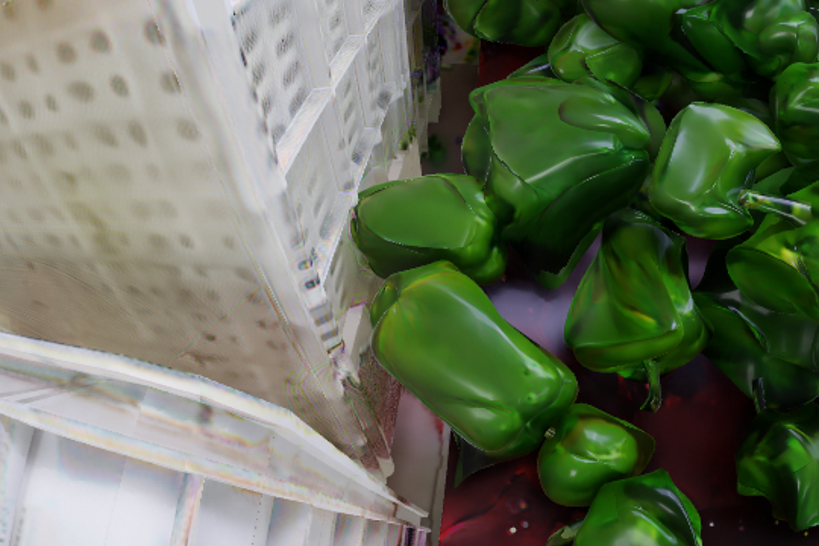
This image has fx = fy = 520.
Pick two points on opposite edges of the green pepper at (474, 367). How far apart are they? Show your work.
True size ≈ 12.3 cm
Edge pixels: (414, 268), (527, 453)
Size in the image = √((527 − 414)² + (453 − 268)²) = 217 px
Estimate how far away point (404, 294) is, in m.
0.28
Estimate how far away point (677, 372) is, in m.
0.31
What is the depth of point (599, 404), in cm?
31.1
